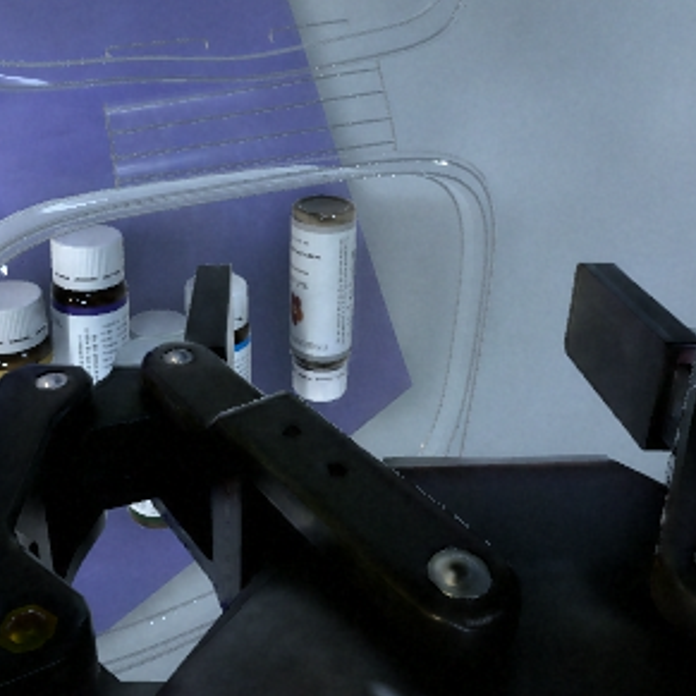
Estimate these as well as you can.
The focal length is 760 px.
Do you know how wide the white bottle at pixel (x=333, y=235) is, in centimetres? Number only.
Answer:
2.3
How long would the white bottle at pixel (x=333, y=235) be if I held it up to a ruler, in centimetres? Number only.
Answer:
6.5
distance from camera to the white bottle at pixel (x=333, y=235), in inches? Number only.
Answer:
10.6
